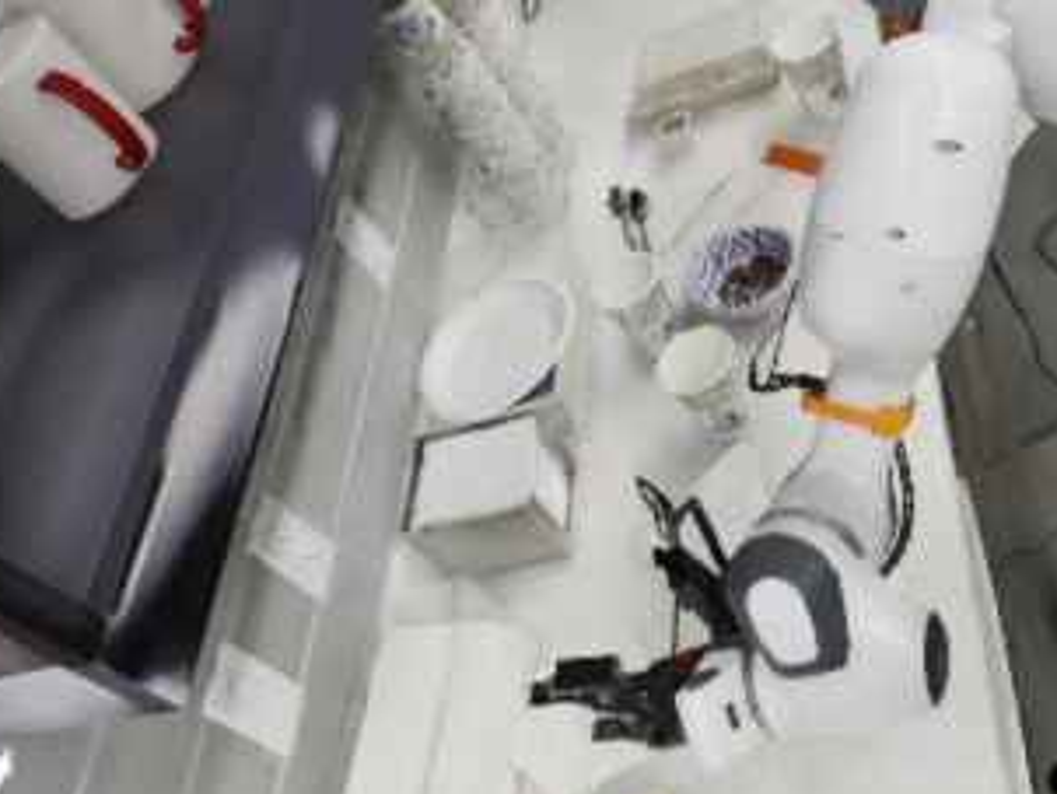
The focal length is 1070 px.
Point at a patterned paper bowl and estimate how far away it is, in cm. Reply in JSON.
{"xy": [705, 299], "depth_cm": 133.2}
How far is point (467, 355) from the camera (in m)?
1.370
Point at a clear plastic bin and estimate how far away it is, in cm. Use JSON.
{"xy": [512, 250], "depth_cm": 146.6}
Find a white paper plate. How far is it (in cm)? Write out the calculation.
Pixel: (512, 341)
Opposite edges: (431, 412), (559, 283)
Apparent size = sqrt((559 - 431)**2 + (412 - 283)**2) = 182 px
Physical size ~ 22.4 cm
Distance = focal length * physical size / apparent size = 1070 * 22.4 / 182 = 131.7 cm
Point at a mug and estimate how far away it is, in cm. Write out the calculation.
Pixel: (26, 82)
Opposite edges: (9, 163), (97, 75)
Apparent size = sqrt((97 - 9)**2 + (163 - 75)**2) = 124 px
Physical size ~ 7.8 cm
Distance = focal length * physical size / apparent size = 1070 * 7.8 / 124 = 67.3 cm
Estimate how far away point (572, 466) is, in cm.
129.8
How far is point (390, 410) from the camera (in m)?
1.293
